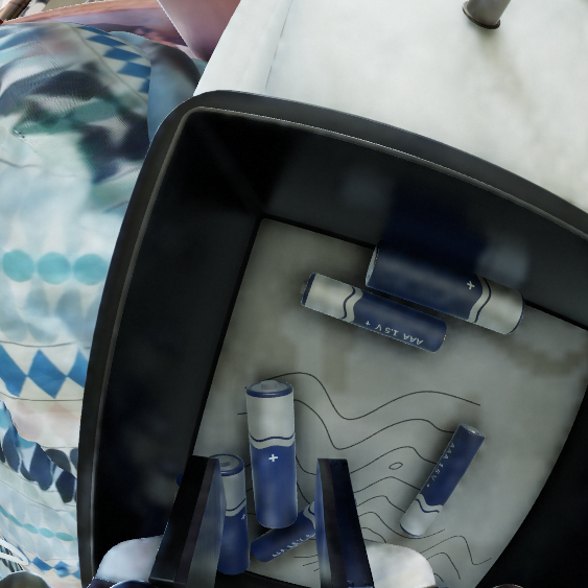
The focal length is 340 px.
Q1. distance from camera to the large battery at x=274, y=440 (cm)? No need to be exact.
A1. The large battery at x=274, y=440 sits about 9 centimetres away.

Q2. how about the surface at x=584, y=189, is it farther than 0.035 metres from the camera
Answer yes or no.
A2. yes

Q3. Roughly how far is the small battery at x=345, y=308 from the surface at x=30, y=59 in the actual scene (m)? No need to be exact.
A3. That's roughly 0.22 metres.

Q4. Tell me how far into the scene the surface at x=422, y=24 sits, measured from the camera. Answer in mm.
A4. 91 millimetres, roughly.

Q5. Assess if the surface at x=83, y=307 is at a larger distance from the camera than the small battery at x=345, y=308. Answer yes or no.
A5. yes

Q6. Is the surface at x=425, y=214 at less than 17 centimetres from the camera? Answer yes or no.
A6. yes

